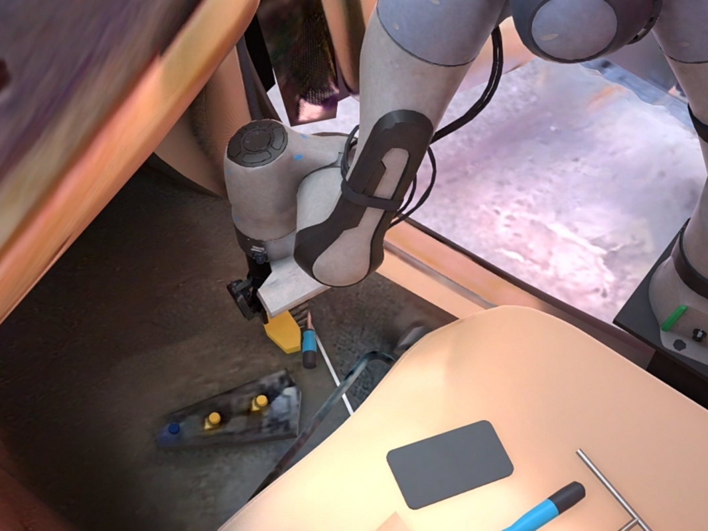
### Who's closer to the camera, the dark grey tapered box near (246, 417) or the blue handled screwdriver near (553, 505)?
The blue handled screwdriver

### Tell me: the short blue screwdriver near (310, 353) or the dark grey rectangular slab near (431, 472), which is nearer the camera?
The dark grey rectangular slab

### So how much further back is the surface at (216, 404) than the surface at (306, 154), then?
Around 0.8 ft

### Please report the distance between the lens and the surface at (286, 376).
Around 4.4 ft

